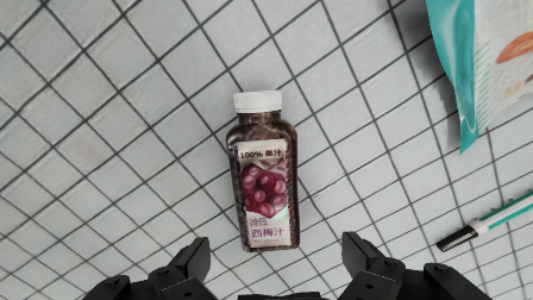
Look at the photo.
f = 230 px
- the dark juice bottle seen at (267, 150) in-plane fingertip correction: left by 0.6 centimeters; up by 6.1 centimeters
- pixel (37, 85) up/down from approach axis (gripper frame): up by 11.9 centimeters
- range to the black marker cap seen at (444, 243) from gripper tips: 25.1 centimeters
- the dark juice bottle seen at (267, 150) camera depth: 19.6 centimeters
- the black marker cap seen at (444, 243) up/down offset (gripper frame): down by 5.5 centimeters
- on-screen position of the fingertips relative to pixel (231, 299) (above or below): above
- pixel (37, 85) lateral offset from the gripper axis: left by 21.3 centimeters
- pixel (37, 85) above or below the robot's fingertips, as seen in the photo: above
